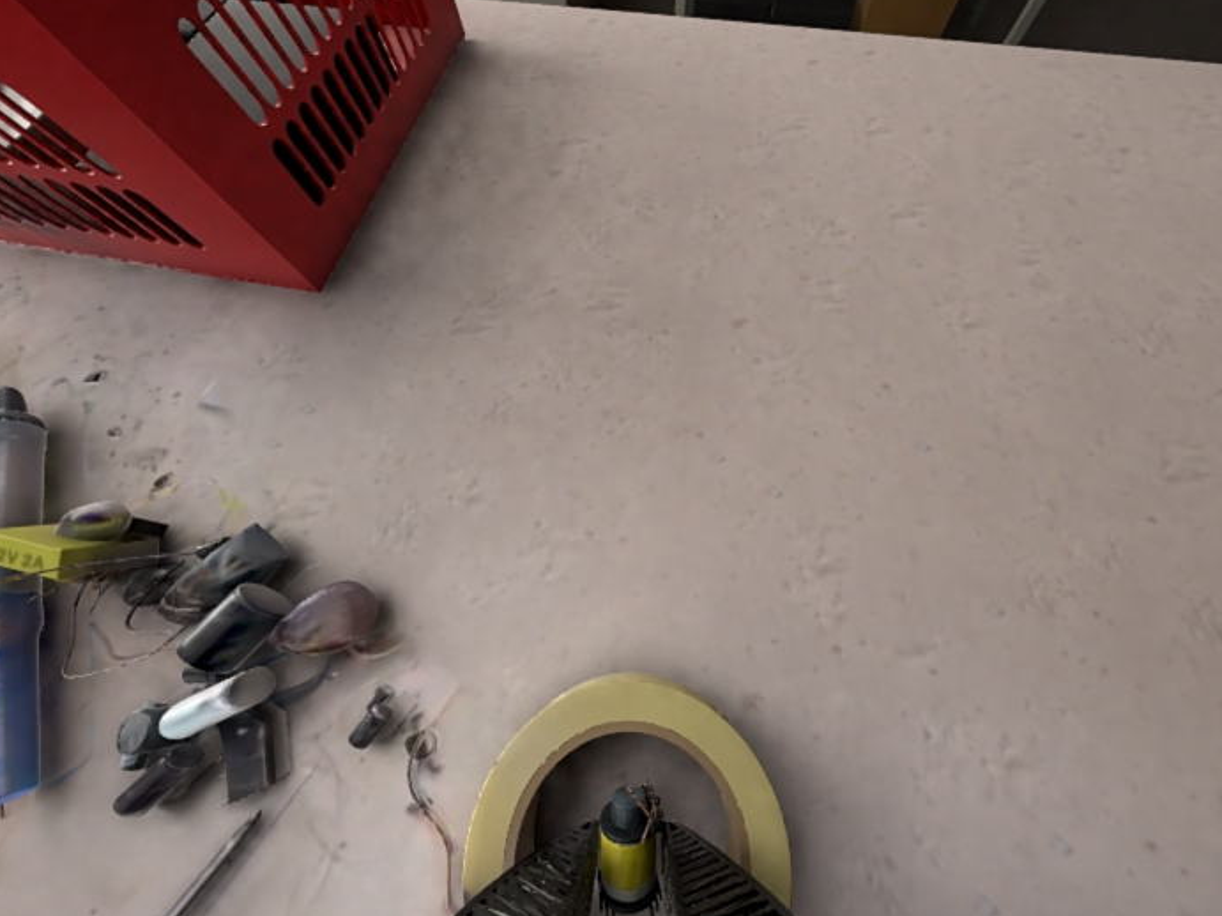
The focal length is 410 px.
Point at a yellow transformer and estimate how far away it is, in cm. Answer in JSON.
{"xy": [94, 543], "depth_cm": 15.7}
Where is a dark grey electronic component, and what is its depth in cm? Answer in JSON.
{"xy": [244, 736], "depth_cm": 15.0}
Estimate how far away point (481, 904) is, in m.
0.097
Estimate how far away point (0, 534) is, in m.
0.149
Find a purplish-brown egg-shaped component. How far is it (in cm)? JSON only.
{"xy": [340, 614], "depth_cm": 15.7}
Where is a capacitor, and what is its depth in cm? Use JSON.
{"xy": [220, 633], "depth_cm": 14.9}
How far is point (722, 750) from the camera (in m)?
0.131
